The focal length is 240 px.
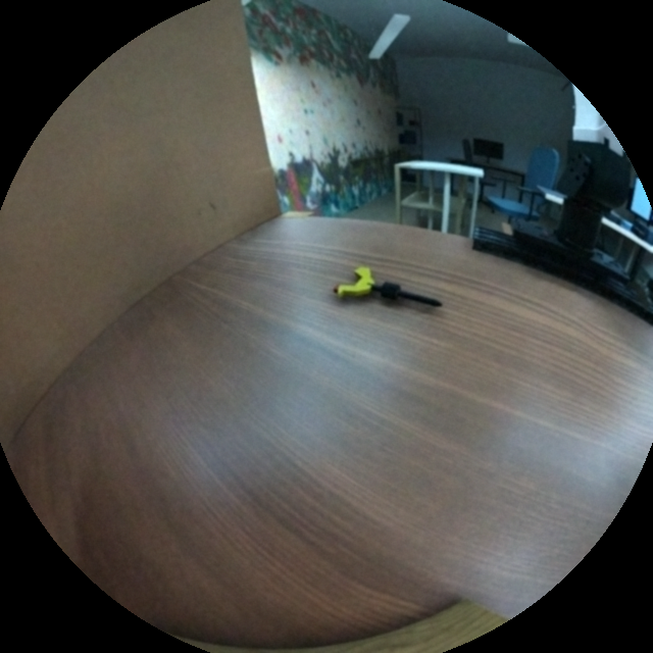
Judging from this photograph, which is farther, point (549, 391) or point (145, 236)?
point (145, 236)

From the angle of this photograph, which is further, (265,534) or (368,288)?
(368,288)

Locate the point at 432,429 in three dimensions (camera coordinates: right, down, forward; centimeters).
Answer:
(5.9, 5.8, 11.7)

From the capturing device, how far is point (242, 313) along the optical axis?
22.2 centimetres

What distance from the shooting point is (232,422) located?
136 mm

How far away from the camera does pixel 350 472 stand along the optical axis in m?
0.11

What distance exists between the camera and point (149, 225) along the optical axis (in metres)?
0.27

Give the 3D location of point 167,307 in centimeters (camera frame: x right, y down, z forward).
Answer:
(-20.3, -2.4, 25.9)

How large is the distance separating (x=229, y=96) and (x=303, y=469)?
1.766 ft

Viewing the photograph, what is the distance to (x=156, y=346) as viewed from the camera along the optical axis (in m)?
0.20

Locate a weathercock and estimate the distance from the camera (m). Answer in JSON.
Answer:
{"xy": [391, 291], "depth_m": 0.196}

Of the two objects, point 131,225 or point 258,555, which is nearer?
point 258,555

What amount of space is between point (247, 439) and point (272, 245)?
29.3 centimetres

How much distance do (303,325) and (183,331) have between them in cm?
13.1

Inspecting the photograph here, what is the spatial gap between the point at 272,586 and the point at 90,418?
222 millimetres

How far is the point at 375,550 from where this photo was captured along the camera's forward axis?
0.07 meters

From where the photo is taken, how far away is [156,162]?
0.760 feet

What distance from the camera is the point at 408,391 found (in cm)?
13.8
